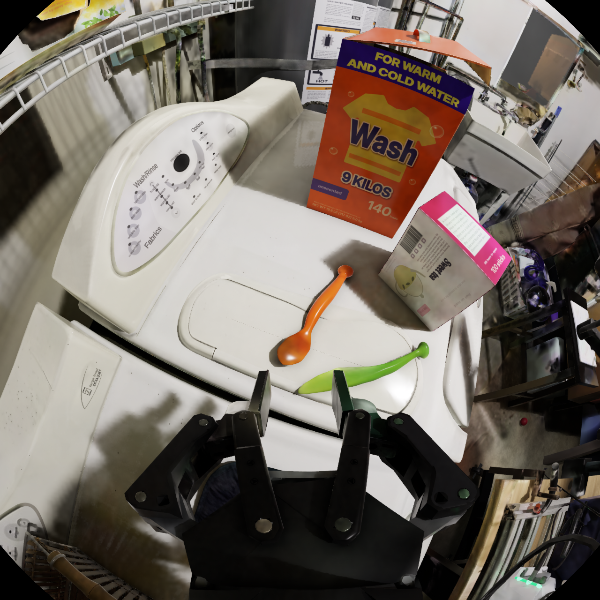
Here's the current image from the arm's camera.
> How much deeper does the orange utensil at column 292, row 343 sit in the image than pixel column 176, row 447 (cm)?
21.3
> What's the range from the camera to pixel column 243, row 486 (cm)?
7.7
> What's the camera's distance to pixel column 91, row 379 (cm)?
25.4
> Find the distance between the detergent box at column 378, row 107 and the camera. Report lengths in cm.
24.1
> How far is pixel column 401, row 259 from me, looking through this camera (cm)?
32.7
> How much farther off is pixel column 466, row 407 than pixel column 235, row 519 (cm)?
30.5
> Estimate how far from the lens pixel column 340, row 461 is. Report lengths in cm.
8.9
